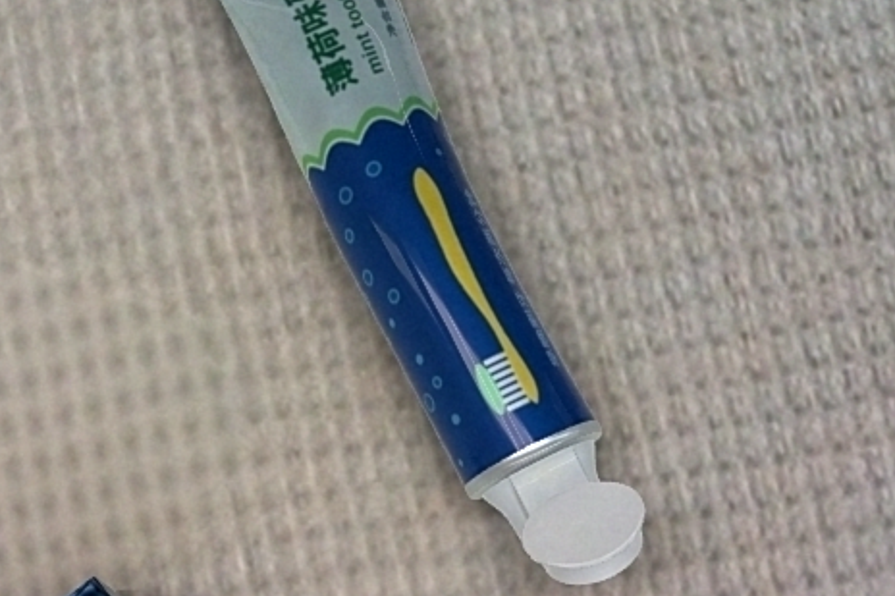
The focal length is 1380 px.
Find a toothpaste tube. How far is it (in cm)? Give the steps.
Pixel: (490, 406)
Edges: (358, 286), (487, 219)
Apparent size = sqrt((487 - 358)**2 + (286 - 219)**2) = 145 px
True size ~ 3.8 cm
Depth = focal length * true size / apparent size = 1380 * 3.8 / 145 = 36.2 cm
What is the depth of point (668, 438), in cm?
37.7
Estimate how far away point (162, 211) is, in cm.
38.6
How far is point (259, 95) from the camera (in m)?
0.39
